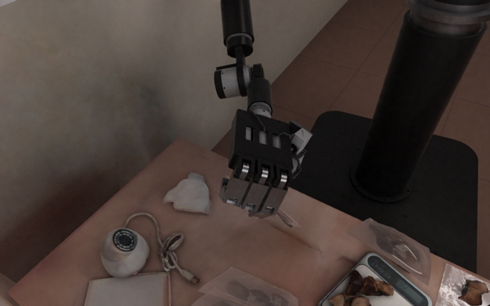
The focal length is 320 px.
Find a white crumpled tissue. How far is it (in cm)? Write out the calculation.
Location: (193, 192)
Edge pixels: (185, 210), (190, 172)
Apparent size = sqrt((190 - 185)**2 + (210 - 172)**2) = 38 px
Physical size ~ 9.3 cm
Distance = focal length * physical size / apparent size = 320 * 9.3 / 38 = 78.3 cm
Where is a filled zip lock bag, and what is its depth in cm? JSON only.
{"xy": [281, 214], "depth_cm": 59.7}
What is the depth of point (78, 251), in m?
0.699
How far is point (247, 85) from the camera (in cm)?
70.0
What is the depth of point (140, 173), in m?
0.843
